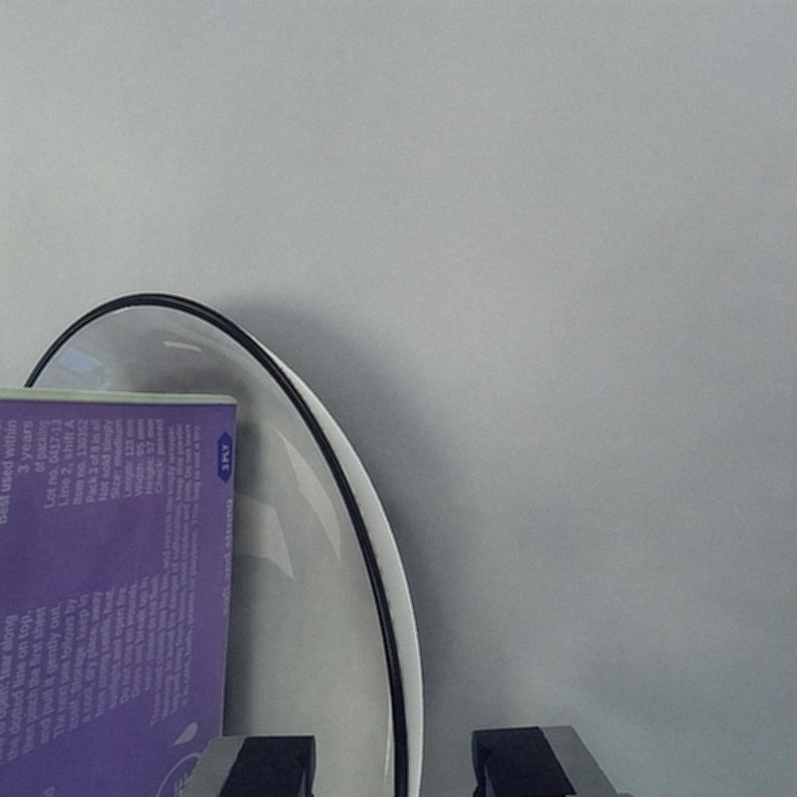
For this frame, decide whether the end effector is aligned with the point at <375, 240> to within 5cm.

No.

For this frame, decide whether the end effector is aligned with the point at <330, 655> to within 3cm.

Yes.

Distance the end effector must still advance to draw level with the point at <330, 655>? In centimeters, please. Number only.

4.6

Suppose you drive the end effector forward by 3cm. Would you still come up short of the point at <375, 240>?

Yes.

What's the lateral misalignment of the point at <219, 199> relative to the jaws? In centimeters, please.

left: 5.7

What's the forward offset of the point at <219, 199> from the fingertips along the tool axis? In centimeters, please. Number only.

8.7

